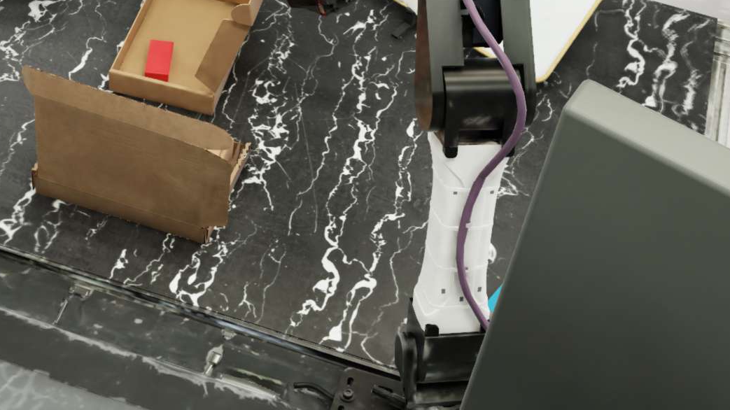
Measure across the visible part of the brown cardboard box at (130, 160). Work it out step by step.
Physical size ≈ 21.9 cm
Edges: (35, 130), (231, 192)
Apparent size = √((231 - 35)² + (192 - 130)²) = 206 px
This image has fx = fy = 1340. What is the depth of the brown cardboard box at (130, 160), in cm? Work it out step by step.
Depth = focal length × physical size / apparent size = 1340 × 21.9 / 206 = 142.5 cm
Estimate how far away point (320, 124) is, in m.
1.612
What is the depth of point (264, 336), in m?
1.400
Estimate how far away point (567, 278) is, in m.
0.694
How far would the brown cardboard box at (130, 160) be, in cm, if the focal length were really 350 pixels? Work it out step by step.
Depth = focal length × physical size / apparent size = 350 × 21.9 / 206 = 37.2 cm
